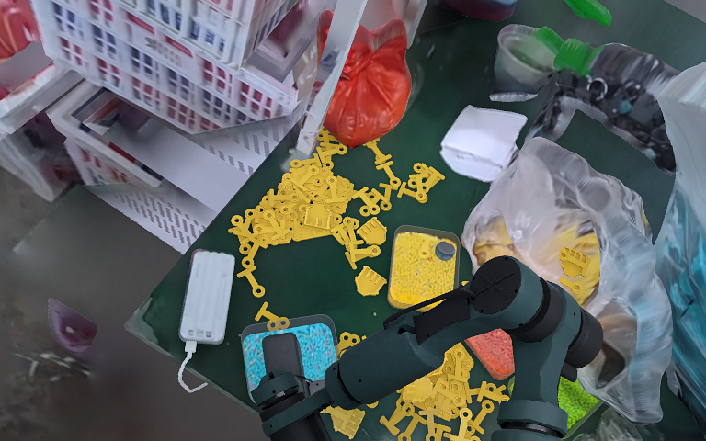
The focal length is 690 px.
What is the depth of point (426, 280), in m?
1.172
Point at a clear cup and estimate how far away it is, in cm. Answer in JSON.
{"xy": [519, 53], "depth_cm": 138.2}
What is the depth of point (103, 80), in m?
1.629
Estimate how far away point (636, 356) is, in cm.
101.0
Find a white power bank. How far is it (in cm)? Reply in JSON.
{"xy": [218, 271], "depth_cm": 112.1}
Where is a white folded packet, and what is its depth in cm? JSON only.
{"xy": [476, 144], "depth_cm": 132.4}
